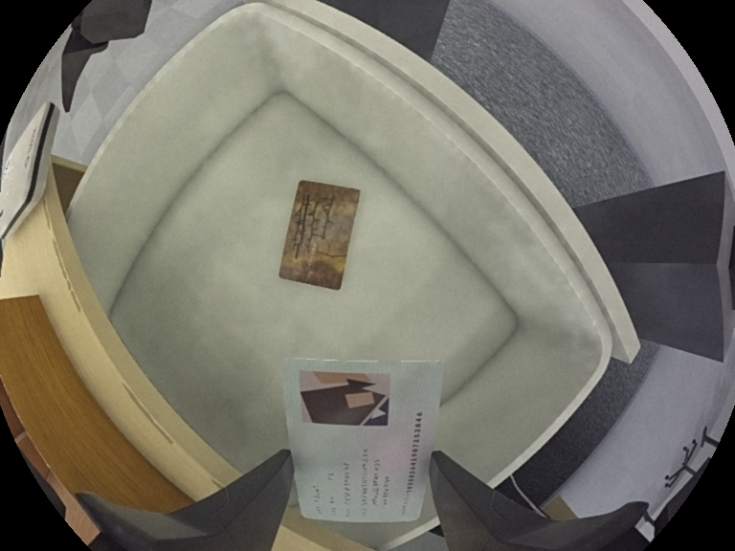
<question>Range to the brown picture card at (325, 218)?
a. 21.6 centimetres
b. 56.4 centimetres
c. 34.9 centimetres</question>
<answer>a</answer>
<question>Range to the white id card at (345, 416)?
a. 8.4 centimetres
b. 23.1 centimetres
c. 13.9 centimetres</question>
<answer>a</answer>
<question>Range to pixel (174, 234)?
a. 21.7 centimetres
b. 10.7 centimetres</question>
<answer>a</answer>
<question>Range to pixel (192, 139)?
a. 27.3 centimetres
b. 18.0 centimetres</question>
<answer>b</answer>
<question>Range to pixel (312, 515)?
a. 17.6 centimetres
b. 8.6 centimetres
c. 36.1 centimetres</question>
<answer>b</answer>
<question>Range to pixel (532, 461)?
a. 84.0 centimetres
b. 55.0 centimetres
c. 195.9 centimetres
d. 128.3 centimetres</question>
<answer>a</answer>
